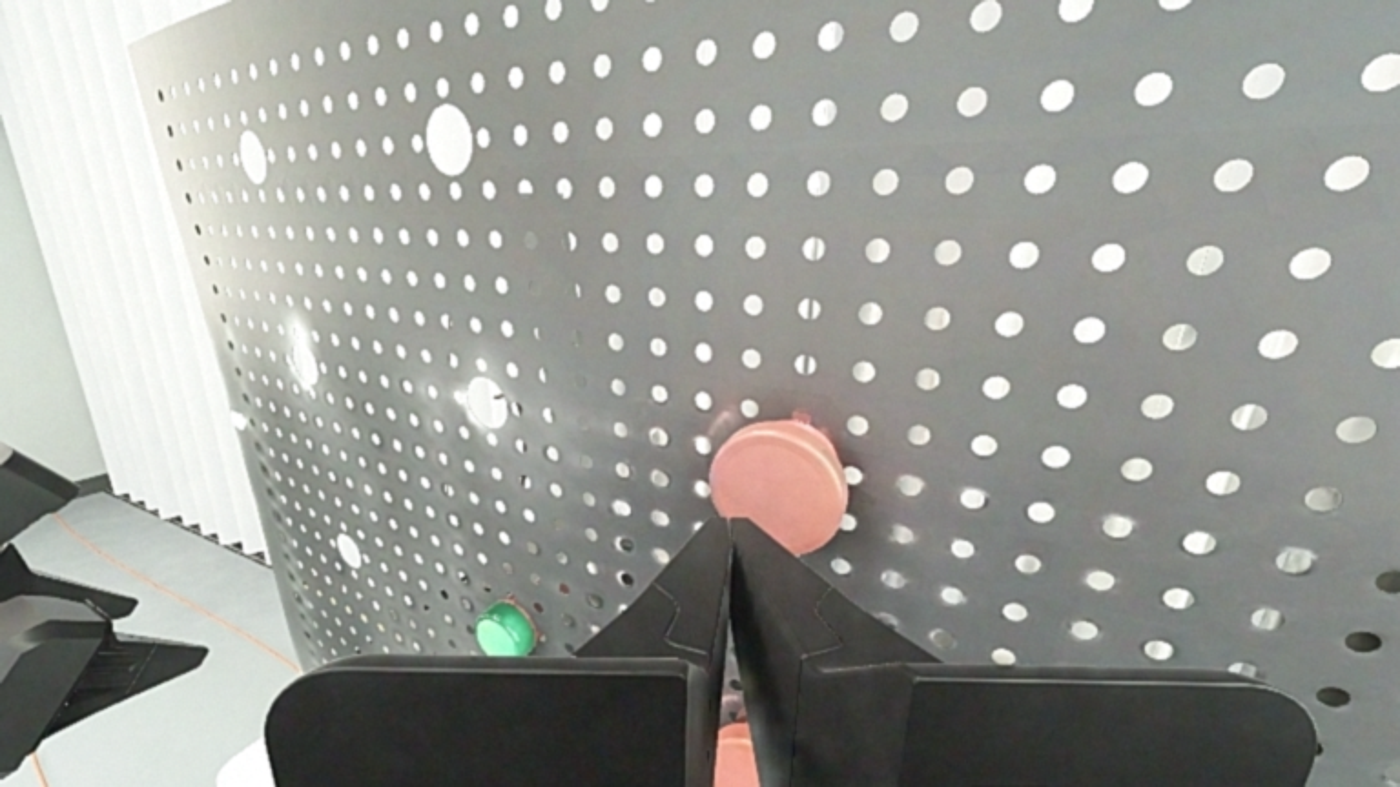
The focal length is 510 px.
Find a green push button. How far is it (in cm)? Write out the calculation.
Position in the image: (514, 638)
Edges: (473, 628), (531, 628)
Span in the image = 531 - 473 = 58 px
Physical span ≈ 2.7 cm
Distance = focal length × physical span / span in the image = 510 × 2.7 / 58 = 23.7 cm
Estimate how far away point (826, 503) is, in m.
0.13
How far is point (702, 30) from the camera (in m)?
0.13
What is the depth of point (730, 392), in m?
0.16
